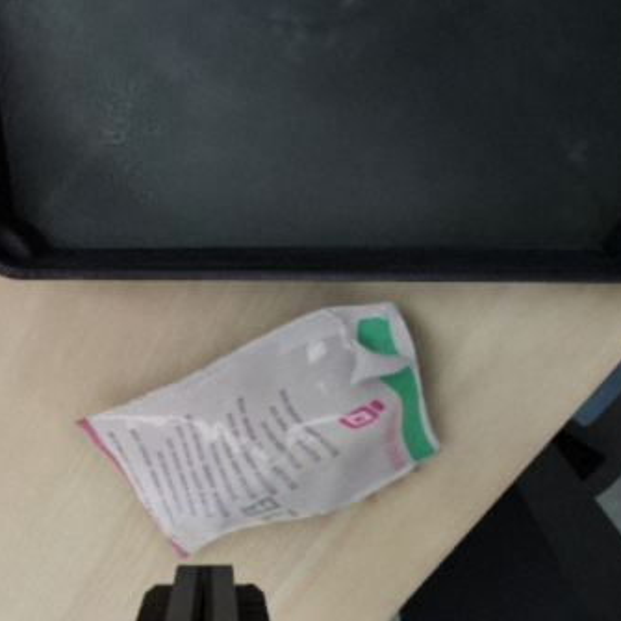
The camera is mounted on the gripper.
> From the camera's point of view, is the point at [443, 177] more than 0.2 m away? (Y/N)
Y
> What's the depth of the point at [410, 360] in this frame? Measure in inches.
10.6
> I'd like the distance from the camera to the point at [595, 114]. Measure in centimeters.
26.7
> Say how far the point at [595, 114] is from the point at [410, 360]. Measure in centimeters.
11.3
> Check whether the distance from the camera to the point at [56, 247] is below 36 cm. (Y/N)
Y
